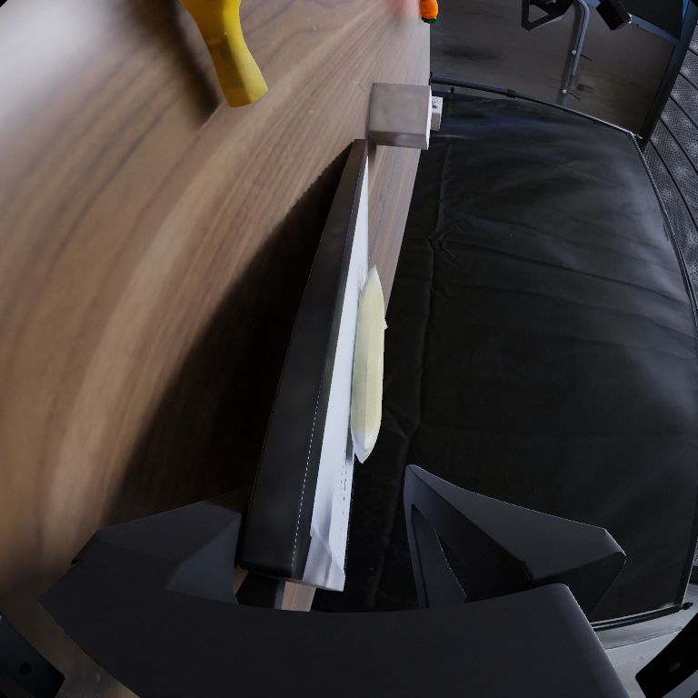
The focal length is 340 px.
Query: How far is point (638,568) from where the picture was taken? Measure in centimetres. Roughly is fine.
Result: Close to 42 centimetres.
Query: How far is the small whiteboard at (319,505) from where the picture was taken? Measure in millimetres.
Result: Depth: 86 millimetres.
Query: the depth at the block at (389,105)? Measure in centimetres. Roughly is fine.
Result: Estimated at 25 centimetres.
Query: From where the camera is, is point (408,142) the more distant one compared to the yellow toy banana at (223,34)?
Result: yes
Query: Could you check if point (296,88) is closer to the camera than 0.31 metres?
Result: yes
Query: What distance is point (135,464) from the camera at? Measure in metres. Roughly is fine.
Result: The camera is 0.08 metres from point (135,464).
